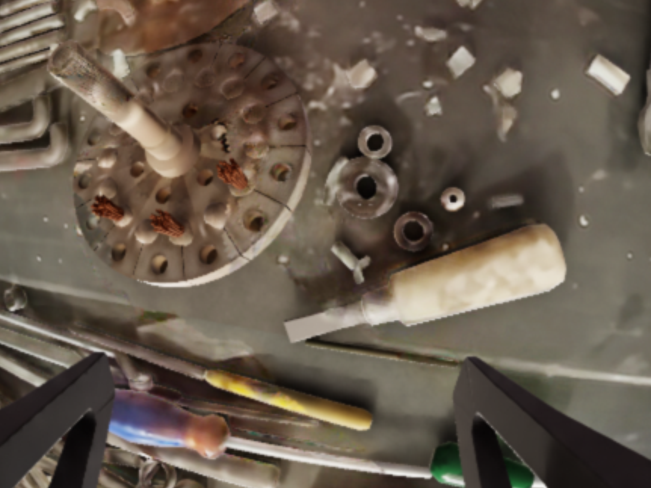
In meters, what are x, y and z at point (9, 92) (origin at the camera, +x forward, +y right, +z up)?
(0.294, -0.232, 0.118)

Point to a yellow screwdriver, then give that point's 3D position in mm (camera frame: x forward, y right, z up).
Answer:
(333, 408), at (256, 5, -91)

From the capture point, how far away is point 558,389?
233mm

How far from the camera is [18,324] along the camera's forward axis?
0.315 metres

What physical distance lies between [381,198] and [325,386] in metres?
0.111

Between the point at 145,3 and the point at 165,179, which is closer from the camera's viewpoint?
the point at 165,179

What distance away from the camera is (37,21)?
0.279 m

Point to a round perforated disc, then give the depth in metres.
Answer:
[141,117], 0.188 metres

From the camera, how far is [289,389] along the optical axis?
0.273 metres

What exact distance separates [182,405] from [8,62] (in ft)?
0.938

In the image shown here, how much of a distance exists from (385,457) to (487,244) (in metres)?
0.139

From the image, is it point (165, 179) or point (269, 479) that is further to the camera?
point (269, 479)

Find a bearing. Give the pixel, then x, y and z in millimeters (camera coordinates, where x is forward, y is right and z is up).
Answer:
(369, 206), at (237, 22, 19)

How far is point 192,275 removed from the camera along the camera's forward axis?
21.5 centimetres

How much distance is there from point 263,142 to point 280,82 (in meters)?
0.035

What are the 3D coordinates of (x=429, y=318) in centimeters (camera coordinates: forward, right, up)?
(22.2, 4.9, -3.4)

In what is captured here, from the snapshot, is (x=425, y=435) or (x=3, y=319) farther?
(x=3, y=319)

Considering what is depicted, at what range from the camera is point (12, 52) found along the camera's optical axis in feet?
0.936

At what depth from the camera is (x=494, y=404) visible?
0.094 metres

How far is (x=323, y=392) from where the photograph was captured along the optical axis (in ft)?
0.878
